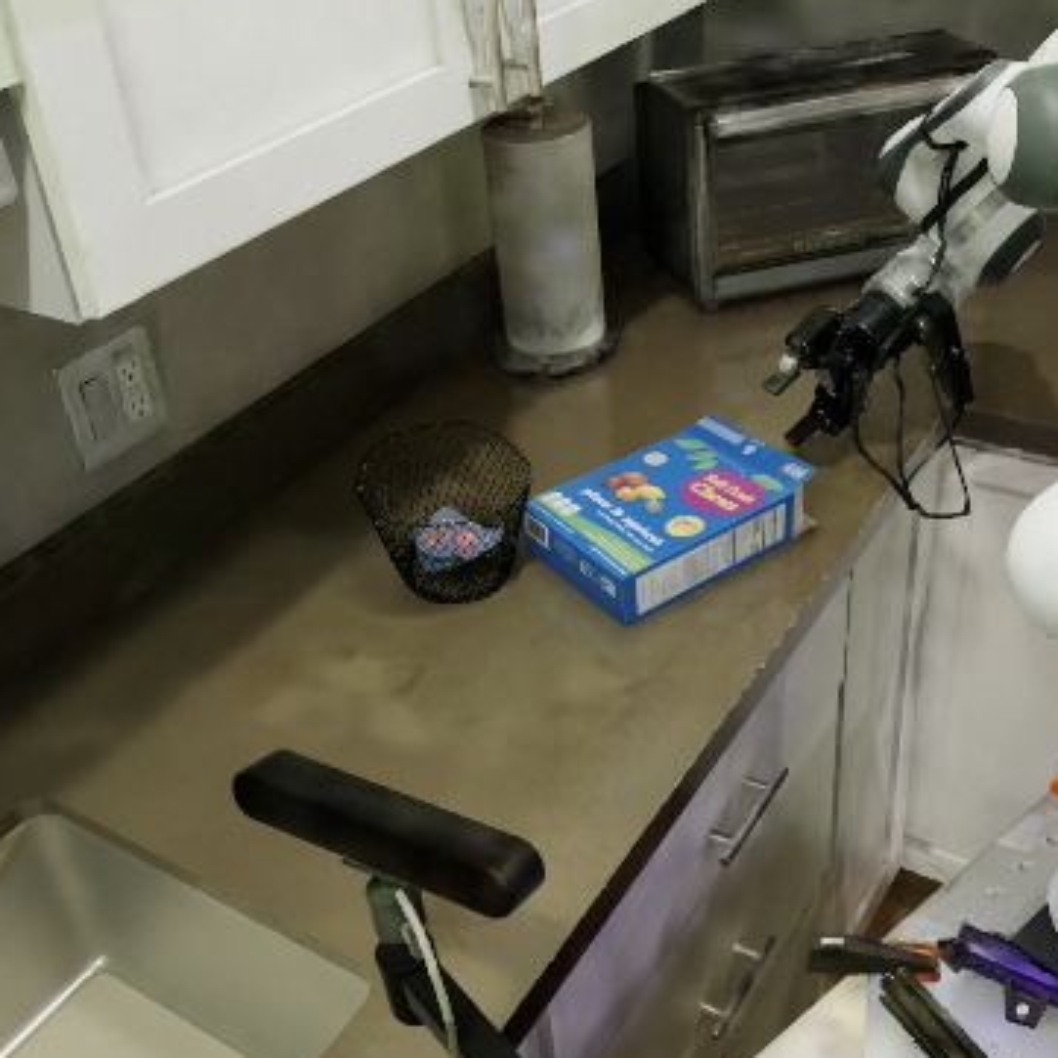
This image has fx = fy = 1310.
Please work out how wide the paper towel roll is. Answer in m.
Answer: 0.13 m
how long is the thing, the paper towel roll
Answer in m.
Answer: 0.29 m
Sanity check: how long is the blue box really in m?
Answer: 0.27 m
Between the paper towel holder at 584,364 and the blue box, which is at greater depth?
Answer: the paper towel holder
